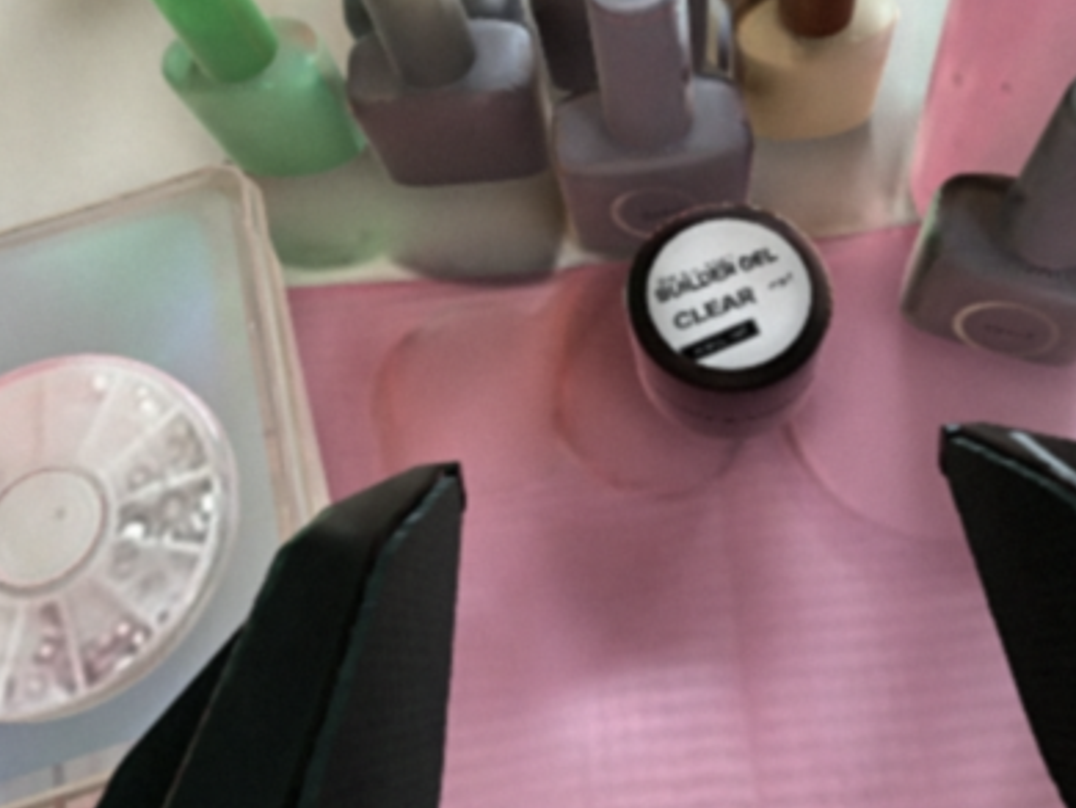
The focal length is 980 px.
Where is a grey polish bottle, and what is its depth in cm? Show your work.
Position in the image: (395, 114)
Edge pixels: (353, 116), (546, 93)
Size in pixels = √((546 - 353)² + (116 - 93)²) = 194 px
Physical size ≈ 3.8 cm
Distance = focal length × physical size / size in pixels = 980 × 3.8 / 194 = 19.2 cm
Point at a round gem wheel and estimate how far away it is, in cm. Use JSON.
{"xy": [9, 605], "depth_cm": 15.2}
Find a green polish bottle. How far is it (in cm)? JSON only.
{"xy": [252, 114], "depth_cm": 19.7}
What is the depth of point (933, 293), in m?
0.183
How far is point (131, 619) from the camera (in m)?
0.150
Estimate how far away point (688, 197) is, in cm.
19.2
